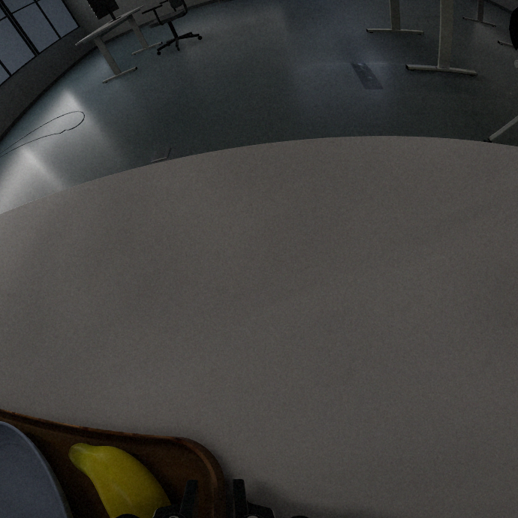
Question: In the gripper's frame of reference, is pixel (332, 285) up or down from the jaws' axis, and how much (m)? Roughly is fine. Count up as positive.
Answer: 0.13

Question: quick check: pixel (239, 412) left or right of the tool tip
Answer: right

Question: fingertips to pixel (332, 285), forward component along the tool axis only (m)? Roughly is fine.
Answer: 0.05

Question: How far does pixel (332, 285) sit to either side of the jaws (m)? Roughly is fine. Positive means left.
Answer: -0.08

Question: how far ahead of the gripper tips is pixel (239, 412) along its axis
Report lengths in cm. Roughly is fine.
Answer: 3

